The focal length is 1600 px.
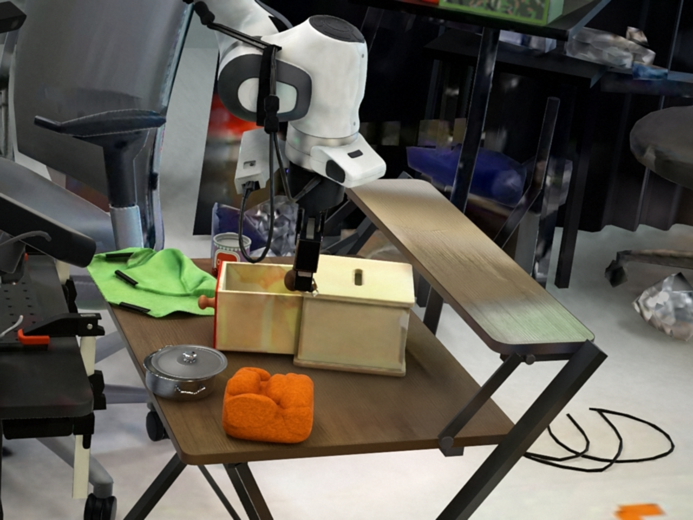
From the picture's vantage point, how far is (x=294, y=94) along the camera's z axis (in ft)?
6.26

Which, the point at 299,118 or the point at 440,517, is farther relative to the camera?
the point at 440,517

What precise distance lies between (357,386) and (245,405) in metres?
0.25

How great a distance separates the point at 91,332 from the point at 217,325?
0.733 feet

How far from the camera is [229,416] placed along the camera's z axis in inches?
76.67

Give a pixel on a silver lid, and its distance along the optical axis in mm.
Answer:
(176,356), 2095 mm

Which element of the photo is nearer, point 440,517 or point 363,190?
point 440,517

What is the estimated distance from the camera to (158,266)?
7.973ft

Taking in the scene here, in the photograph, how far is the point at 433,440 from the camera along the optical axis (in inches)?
79.90

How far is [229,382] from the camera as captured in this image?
6.450ft

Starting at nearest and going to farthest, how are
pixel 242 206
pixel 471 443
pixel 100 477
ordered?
pixel 242 206, pixel 471 443, pixel 100 477

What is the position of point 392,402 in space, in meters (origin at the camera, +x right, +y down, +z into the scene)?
(0.061, 0.188, 2.115)

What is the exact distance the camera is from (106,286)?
7.779 ft

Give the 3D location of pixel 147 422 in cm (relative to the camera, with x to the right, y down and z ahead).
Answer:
(-42.2, 34.5, 340.4)

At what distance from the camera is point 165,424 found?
79.03 inches

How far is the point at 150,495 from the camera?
2.67 metres

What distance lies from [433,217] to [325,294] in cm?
34.5

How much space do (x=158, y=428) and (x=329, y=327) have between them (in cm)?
127.6

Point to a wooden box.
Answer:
(342,319)
